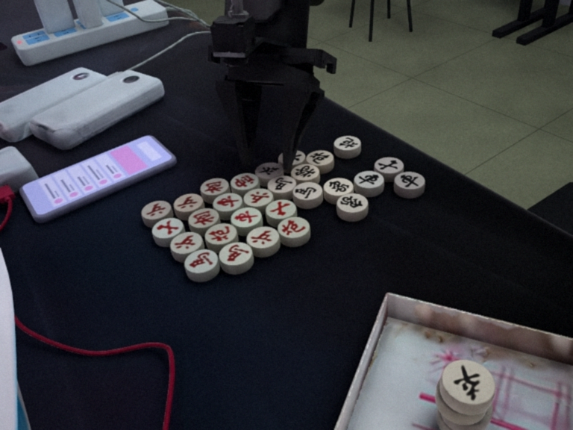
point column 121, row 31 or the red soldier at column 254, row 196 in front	the red soldier at column 254, row 196
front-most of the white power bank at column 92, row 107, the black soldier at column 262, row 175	the black soldier
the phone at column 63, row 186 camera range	51.0 cm
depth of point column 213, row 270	40.3 cm
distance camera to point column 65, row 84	65.9 cm
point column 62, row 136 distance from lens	56.5 cm
